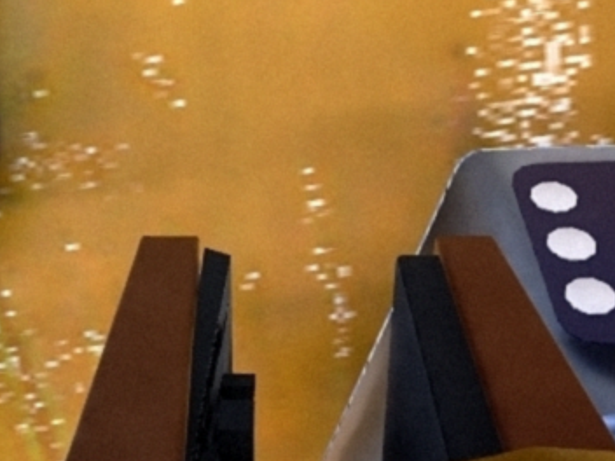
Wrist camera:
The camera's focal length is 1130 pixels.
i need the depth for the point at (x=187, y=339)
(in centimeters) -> 7.0
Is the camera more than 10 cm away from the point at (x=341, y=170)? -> Yes.
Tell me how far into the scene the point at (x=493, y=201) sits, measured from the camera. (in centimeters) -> 17.9
